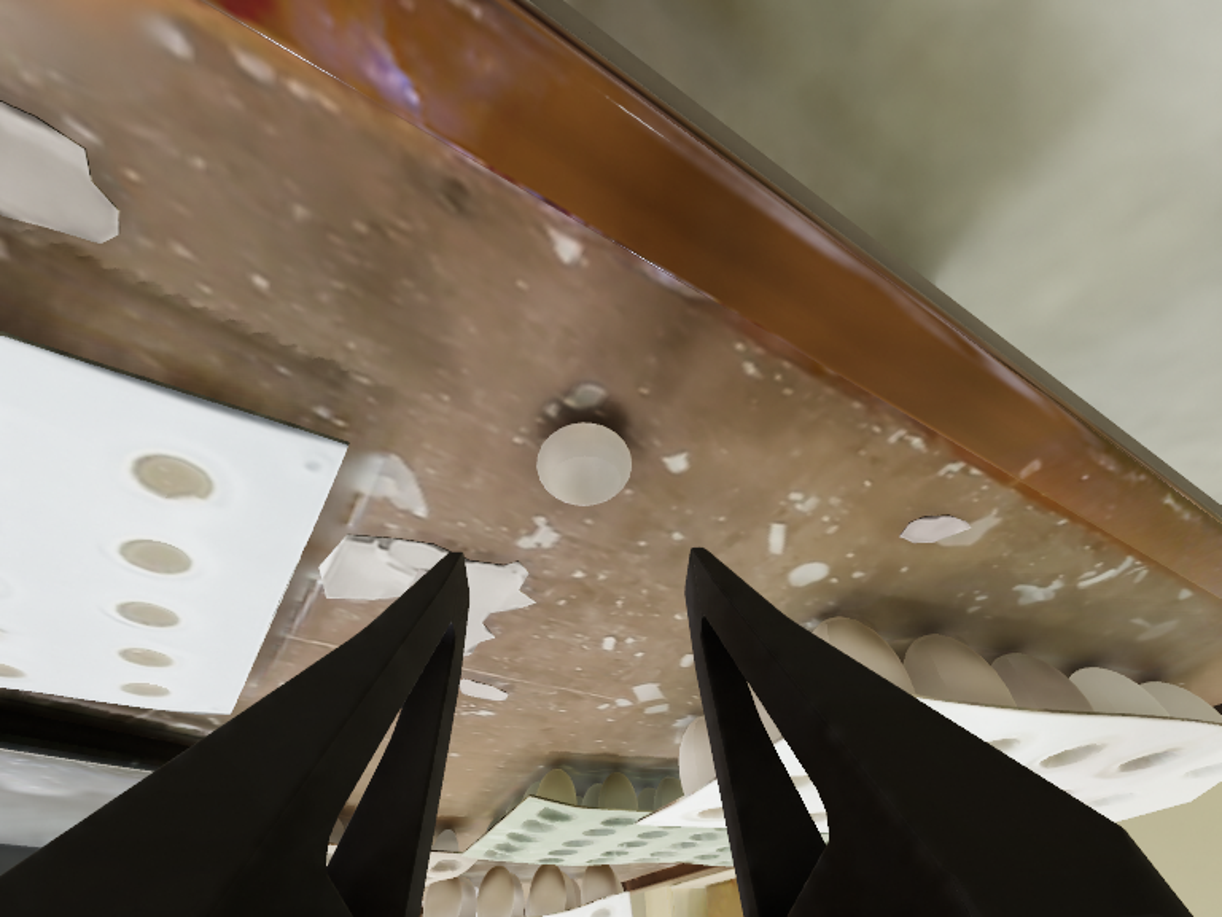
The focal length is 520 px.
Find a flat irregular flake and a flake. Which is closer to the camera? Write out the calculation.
Flat irregular flake: at (37, 152), depth ~ 8.7 cm
Flake: at (939, 529), depth ~ 17.7 cm
Comparison: 8.7 < 17.7
Closer: flat irregular flake
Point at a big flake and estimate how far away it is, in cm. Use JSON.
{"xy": [361, 569], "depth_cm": 17.4}
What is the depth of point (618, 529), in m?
0.17
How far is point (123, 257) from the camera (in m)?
0.10
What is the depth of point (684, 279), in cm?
11.2
